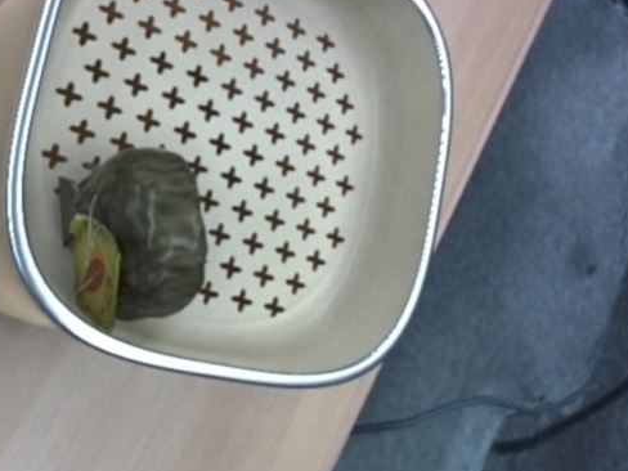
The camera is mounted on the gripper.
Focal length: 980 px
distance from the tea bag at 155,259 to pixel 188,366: 3.7 cm
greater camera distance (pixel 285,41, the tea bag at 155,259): Pixel 285,41
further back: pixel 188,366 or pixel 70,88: Pixel 70,88
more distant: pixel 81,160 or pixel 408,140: Pixel 408,140
